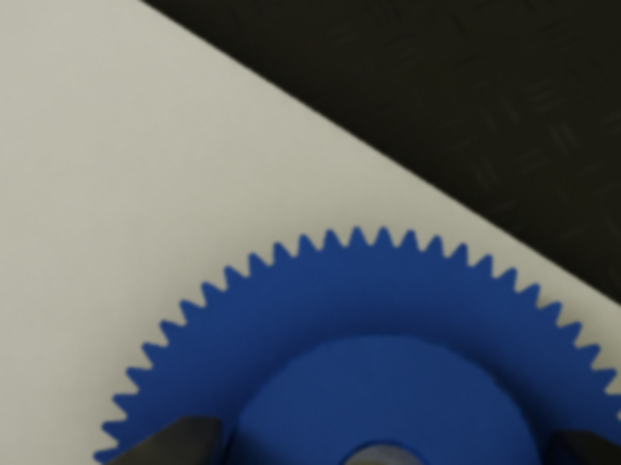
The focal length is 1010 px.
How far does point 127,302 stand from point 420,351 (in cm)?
5.9

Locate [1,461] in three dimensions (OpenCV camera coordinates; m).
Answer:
(-0.043, 0.032, 0.144)

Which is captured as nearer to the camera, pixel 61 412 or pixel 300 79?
pixel 61 412

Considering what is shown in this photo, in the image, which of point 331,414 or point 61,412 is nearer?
point 331,414

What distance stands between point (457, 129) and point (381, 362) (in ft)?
0.229

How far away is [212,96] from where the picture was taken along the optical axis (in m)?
0.161

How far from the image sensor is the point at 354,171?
158 mm

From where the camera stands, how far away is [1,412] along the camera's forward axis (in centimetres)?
14.6

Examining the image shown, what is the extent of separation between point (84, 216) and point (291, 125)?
0.116ft

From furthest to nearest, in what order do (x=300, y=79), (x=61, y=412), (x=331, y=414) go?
1. (x=300, y=79)
2. (x=61, y=412)
3. (x=331, y=414)

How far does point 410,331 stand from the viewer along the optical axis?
4.64 inches

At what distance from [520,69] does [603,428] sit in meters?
0.074

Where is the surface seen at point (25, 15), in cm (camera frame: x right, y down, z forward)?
(-4.7, -3.6, 16.5)

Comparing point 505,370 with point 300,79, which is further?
point 300,79

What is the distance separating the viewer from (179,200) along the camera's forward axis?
0.156 m

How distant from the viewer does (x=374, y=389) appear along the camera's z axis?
0.105 meters

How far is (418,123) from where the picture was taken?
0.167m

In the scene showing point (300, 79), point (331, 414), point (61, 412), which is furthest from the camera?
point (300, 79)

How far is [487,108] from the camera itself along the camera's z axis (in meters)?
0.168

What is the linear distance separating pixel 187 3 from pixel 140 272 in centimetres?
5.0

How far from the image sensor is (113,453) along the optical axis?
0.371 ft

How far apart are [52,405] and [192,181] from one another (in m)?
0.039

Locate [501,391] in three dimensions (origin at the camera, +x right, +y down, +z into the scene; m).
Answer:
(0.020, 0.016, 0.106)
